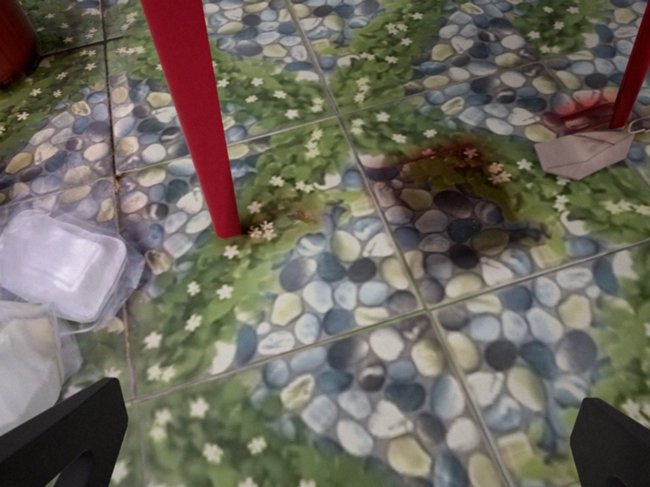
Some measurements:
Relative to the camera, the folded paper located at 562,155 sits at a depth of 765 mm.
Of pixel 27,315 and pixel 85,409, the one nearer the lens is pixel 85,409.
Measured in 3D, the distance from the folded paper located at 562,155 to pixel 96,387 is 805 mm.
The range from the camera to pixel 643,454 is 82 mm.
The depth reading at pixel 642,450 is 82 mm.
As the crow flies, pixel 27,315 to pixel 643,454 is 668 mm.
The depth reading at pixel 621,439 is 88 mm.
